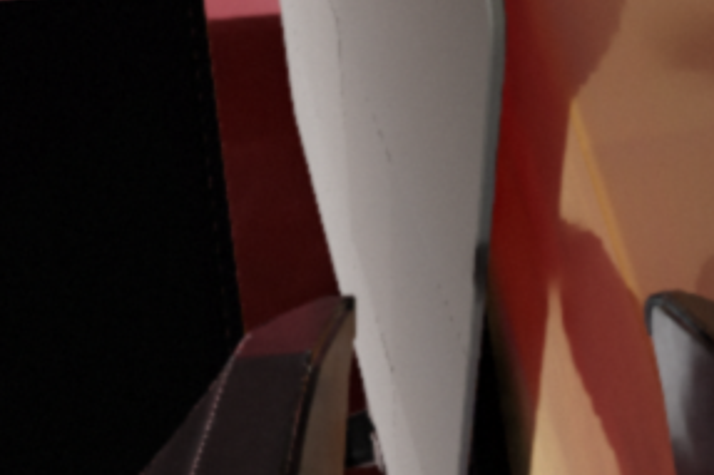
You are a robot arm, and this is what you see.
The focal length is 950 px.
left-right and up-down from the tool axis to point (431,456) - 0.007 meters left, 0.082 meters down
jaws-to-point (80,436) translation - 0.192 meters left, 0.283 meters down, 0.289 meters forward
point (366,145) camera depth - 0.217 meters
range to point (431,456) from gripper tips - 0.104 meters
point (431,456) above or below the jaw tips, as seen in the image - below
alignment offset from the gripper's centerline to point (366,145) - 0.023 meters left, 0.029 meters down
